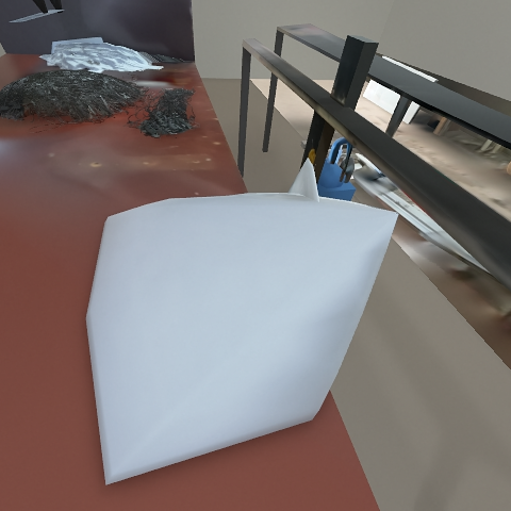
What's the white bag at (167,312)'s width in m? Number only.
0.232
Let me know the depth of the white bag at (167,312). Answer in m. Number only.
0.183
